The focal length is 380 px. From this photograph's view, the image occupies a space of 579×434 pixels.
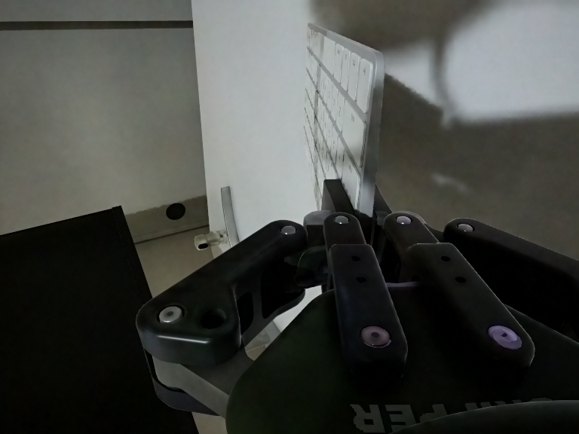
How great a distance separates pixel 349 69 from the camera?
0.153 meters

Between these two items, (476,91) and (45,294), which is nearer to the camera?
(476,91)

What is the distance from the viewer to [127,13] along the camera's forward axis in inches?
30.95

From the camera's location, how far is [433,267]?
0.097 meters

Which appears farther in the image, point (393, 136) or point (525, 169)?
point (393, 136)

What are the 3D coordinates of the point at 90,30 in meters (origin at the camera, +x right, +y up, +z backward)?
(-0.424, 0.399, -0.813)

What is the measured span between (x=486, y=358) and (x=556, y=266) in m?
0.048

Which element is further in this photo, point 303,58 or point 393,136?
point 303,58

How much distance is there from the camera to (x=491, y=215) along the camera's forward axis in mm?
261

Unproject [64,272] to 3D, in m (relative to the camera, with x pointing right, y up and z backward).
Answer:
(-0.372, -0.092, -0.630)

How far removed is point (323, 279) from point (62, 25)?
91.4cm

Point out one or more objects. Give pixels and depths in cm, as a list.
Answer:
- white keyboard (335,102): 18.7 cm

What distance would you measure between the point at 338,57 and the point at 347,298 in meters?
0.130

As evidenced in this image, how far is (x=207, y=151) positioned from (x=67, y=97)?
0.346 meters

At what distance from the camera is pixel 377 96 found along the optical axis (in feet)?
0.388

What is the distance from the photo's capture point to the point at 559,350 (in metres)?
0.080

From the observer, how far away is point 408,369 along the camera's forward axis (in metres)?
0.076

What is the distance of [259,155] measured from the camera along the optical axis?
58.3cm
